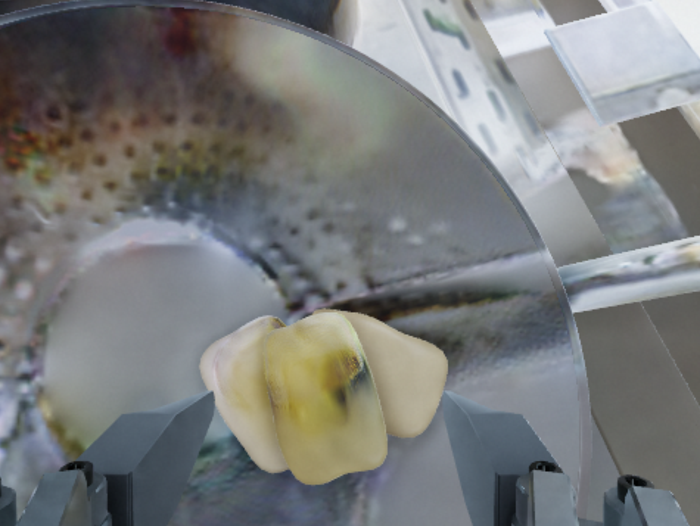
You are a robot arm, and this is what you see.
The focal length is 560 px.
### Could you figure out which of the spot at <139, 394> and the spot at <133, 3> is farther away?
the spot at <139, 394>

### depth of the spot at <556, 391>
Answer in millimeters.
246 mm

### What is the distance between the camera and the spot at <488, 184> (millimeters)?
275 mm

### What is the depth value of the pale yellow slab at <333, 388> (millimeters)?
269 mm

